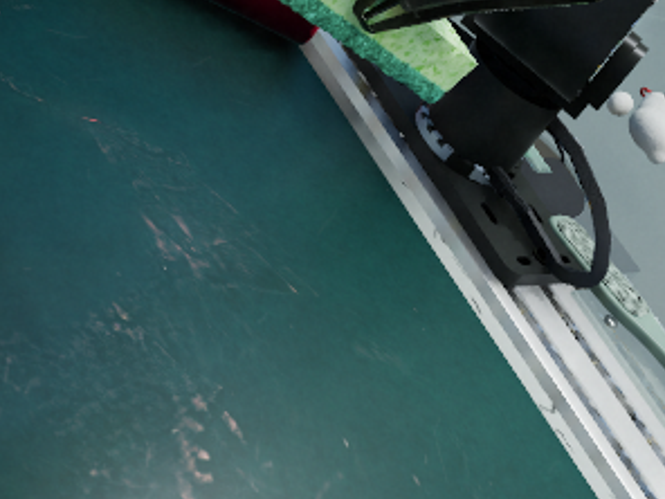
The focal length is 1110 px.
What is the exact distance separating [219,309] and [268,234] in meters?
0.063

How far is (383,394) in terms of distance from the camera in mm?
487

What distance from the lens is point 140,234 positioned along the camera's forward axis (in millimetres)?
483

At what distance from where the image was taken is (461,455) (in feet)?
1.590

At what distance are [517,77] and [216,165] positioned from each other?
6.83 inches

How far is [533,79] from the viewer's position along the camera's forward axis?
60.1 centimetres

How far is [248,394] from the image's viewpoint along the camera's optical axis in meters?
0.448

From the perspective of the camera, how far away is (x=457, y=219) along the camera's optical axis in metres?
0.614

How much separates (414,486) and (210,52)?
27.1cm

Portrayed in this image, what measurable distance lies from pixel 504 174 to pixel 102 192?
23.8 cm

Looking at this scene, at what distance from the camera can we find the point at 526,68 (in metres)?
0.600

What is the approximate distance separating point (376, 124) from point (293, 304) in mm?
185

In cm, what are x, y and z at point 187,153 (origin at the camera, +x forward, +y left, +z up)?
(53.8, 6.7, 4.4)

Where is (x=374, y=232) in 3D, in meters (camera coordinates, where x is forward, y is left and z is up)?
(0.570, -0.022, 0.008)

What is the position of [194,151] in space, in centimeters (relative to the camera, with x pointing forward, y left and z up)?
(54.2, 6.4, 4.6)

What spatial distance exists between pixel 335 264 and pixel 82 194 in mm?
122

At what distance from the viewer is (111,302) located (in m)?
0.447

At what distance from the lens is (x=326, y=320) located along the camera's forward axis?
0.504 metres
